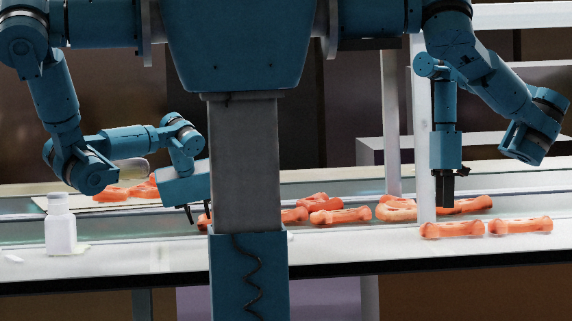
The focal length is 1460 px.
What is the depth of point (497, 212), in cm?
352.4
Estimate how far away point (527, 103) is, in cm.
287.7
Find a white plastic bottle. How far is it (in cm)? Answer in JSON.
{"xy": [64, 235], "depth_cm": 309.4}
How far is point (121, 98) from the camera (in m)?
4.811
